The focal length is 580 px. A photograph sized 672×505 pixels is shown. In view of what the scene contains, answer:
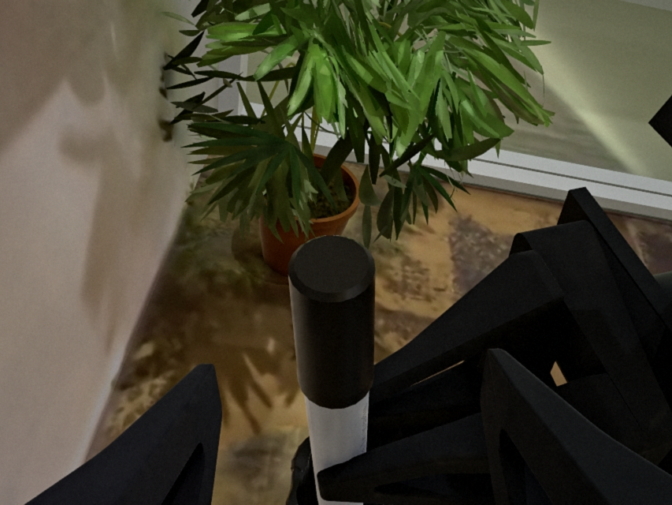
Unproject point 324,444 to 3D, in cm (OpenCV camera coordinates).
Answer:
(-0.3, 4.9, 14.8)

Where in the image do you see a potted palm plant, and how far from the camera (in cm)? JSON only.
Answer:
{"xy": [284, 212], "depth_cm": 77.4}

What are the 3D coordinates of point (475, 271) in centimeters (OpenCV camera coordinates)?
(31.2, 4.1, 129.8)

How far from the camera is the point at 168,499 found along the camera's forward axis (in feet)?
0.332

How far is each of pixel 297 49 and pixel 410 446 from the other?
0.486 m

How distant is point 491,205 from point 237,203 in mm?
901

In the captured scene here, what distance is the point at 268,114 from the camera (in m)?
0.758

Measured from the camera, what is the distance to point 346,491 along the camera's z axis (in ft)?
0.523

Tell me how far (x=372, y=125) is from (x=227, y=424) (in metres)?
0.588

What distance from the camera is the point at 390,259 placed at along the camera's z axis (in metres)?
1.279

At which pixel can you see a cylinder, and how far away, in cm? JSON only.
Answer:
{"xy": [332, 280], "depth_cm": 10.2}

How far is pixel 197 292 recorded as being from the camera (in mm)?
1131

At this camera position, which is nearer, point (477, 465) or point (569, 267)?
point (477, 465)

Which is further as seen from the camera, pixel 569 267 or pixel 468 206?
pixel 468 206

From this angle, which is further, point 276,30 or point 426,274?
point 426,274

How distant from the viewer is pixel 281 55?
1.876 feet

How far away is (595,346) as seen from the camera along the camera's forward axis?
14.8 centimetres

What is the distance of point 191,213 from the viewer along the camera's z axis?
1.280 metres
